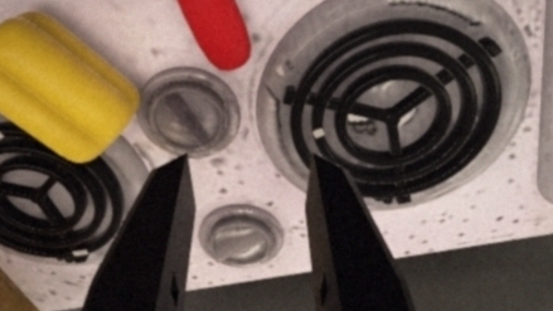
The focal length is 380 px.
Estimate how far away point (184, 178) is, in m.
0.10
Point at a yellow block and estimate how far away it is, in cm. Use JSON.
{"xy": [51, 86], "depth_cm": 15.4}
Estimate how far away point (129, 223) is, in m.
0.08
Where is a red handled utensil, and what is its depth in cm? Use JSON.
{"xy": [227, 49], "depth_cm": 16.8}
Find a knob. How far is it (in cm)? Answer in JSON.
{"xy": [180, 116], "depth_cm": 18.6}
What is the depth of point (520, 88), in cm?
18.0
